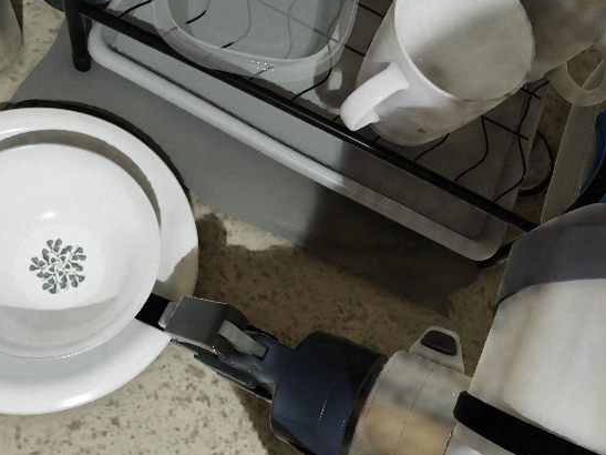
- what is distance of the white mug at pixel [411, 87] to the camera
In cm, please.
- 38.8 cm
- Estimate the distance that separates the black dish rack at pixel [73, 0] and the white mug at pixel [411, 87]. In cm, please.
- 25.0 cm
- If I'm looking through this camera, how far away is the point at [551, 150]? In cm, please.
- 58.2 cm
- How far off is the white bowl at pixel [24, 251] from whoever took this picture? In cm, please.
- 42.1 cm
